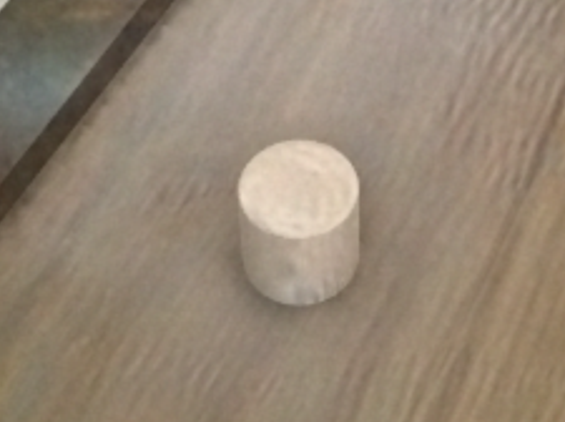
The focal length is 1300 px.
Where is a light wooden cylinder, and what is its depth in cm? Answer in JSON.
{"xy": [320, 204], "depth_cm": 31.0}
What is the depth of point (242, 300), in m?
0.327
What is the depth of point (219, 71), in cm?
37.2
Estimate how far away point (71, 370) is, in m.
0.312
